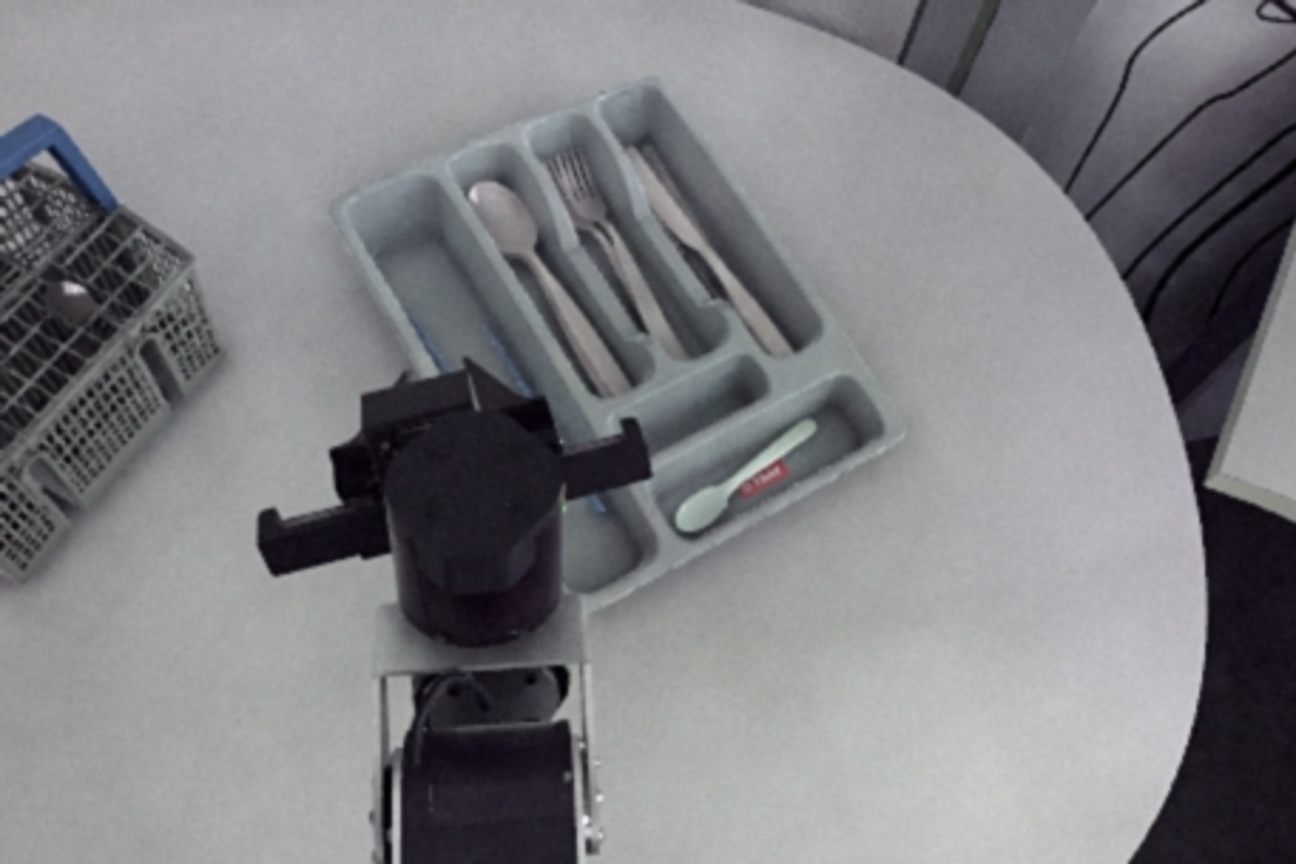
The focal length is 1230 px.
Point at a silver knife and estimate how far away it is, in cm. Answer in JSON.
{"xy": [660, 194], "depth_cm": 98.2}
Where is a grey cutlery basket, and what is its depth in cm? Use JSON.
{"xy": [112, 245], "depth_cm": 81.5}
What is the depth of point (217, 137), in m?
0.962
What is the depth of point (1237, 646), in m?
1.724
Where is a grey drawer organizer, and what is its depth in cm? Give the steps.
Location: (399, 211)
Endpoints: (486, 136), (747, 525)
Size in pixels = sqrt((747 - 486)^2 + (525 - 136)^2) = 468 px
Real size: about 35.6 cm
Distance = focal length * real size / size in pixels = 1230 * 35.6 / 468 = 93.6 cm
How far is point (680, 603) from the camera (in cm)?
85.4
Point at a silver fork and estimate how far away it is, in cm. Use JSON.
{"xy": [649, 319], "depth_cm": 92.7}
